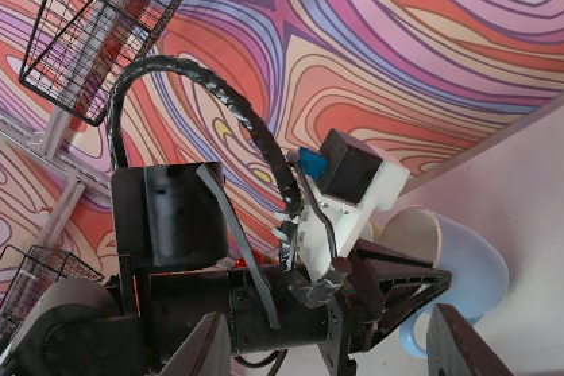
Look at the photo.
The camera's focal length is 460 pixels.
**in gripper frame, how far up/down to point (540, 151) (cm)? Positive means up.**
-14.1

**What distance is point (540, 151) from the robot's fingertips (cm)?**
42.2

